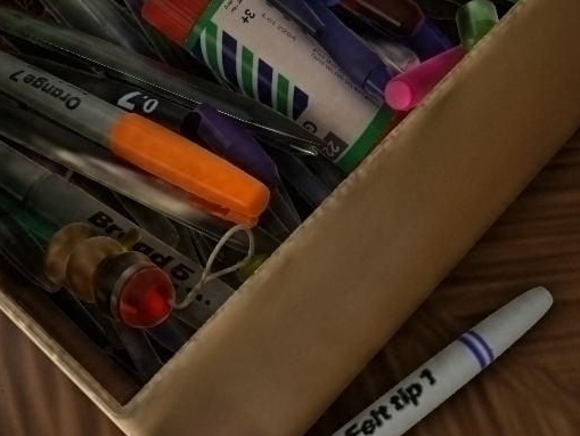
Q: Let me check the distance from the spot at (488, 348) to the cardboard box at (304, 330).
A: Approx. 7.6cm
Q: From this vantage point, how far off is the spot at (554, 41)?
A: Approx. 21.9cm
Q: Verify: the spot at (86, 187) has smaller depth from the camera than the spot at (489, 89). Write 1 for yes and 0 for no.
A: 0
Q: Estimate the distance between the camera and the spot at (256, 305).
A: Approx. 16.8cm
Q: What is the distance between the camera and the cardboard box at (304, 330)?
A: Approx. 19.9cm
Q: in the picture how much farther away the spot at (488, 348) is than the spot at (406, 211)
A: Approx. 4.5cm
Q: Depth estimate for the spot at (540, 308), please.
A: Approx. 25.7cm
Q: Please give distance of the spot at (554, 41) from the spot at (540, 308).
A: Approx. 8.0cm
